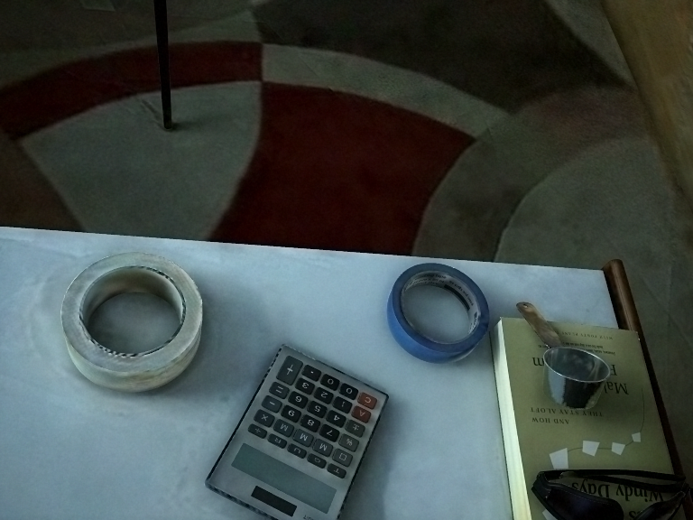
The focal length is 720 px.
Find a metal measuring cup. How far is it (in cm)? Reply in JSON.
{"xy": [586, 385], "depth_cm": 58.6}
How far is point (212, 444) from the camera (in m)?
0.580
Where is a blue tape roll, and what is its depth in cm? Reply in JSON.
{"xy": [425, 346], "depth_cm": 64.1}
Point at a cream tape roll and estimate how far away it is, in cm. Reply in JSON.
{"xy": [164, 367], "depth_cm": 56.7}
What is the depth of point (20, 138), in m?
1.174
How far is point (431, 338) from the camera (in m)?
0.646
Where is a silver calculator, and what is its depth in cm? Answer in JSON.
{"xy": [274, 470], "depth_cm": 56.0}
